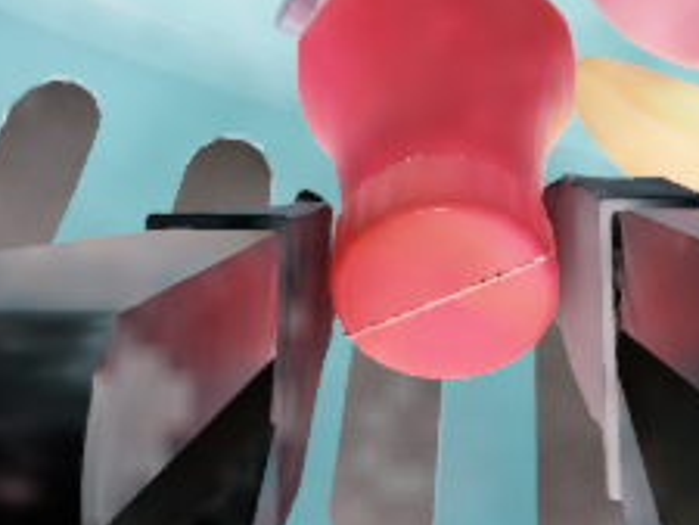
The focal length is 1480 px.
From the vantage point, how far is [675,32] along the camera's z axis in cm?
18.8

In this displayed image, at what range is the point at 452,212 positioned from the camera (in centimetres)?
12.3

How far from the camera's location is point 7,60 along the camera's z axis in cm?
23.0

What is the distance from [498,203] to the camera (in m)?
0.125

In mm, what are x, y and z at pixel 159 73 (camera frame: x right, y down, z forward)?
(-31, -31, 240)

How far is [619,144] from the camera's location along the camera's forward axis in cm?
23.1

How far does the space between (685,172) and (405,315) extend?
112mm

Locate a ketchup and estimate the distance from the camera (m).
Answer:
(476, 35), 0.142 m

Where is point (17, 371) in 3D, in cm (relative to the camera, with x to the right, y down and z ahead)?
(-1.4, 0.5, 6.5)

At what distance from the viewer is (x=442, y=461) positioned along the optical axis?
8.41 inches

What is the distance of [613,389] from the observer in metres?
0.117

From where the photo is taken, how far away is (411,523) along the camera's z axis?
31.6 centimetres
